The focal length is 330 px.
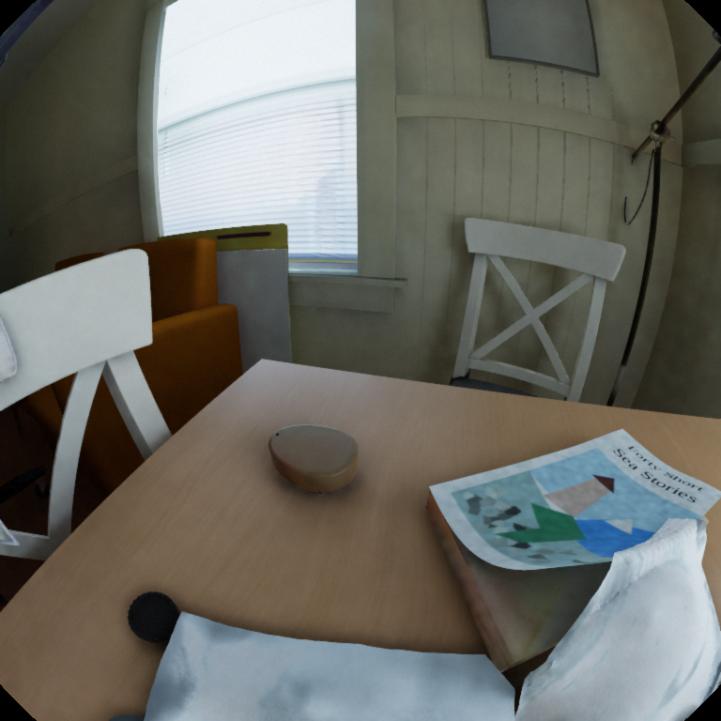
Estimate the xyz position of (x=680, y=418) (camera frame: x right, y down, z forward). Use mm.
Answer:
(395, 71, 274)

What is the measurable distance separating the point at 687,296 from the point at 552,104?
659mm

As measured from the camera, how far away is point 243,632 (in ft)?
0.397

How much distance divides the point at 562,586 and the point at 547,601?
14 mm

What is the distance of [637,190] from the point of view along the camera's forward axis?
0.637m

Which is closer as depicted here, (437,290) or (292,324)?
(437,290)

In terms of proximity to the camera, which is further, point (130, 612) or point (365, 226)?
point (365, 226)

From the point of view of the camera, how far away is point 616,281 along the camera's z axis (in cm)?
77.7

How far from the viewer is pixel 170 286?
99.5 centimetres

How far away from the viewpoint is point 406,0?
1.856 feet

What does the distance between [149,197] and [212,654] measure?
1510 mm

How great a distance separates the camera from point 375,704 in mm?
84

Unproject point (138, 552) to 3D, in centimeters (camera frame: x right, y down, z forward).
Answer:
(-14.8, 12.8, 16.2)

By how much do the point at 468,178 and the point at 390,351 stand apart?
600 mm

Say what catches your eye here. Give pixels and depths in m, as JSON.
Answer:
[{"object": "floor lamp", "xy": [657, 130], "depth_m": 0.421}, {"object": "rounded oval block", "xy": [295, 459], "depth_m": 0.221}, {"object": "dark game disc", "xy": [155, 626], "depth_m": 0.116}, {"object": "chair", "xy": [75, 332], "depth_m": 0.220}]

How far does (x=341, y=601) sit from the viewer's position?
5.95 inches

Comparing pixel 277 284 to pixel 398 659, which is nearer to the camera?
pixel 398 659

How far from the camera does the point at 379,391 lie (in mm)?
351
